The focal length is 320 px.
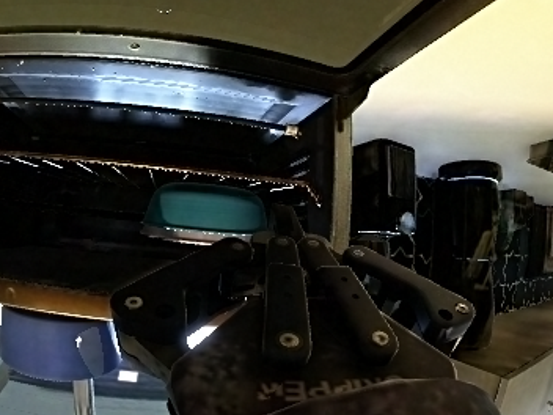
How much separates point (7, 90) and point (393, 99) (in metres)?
0.455

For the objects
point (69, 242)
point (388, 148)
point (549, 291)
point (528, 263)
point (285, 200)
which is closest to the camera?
point (285, 200)

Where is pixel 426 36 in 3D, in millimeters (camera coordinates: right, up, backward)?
(92, 99, -160)

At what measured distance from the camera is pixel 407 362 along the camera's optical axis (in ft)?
0.263

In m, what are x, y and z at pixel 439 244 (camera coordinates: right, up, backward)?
(0.387, -0.086, -0.699)

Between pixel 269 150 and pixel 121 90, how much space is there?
20.0 cm

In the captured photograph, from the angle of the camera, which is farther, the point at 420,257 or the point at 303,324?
the point at 420,257

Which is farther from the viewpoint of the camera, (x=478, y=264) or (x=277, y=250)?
(x=478, y=264)

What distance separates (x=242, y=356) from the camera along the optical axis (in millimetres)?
76

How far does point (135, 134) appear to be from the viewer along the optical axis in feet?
1.278

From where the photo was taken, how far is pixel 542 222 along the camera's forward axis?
1.107m

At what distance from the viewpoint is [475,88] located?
0.334 meters

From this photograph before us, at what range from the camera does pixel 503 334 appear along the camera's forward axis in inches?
29.07

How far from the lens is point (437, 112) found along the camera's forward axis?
422 millimetres

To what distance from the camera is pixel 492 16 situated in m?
0.203

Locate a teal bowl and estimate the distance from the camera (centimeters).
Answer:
(212, 213), 23.5 centimeters

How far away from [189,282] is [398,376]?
0.068m

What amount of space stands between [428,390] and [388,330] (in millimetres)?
42
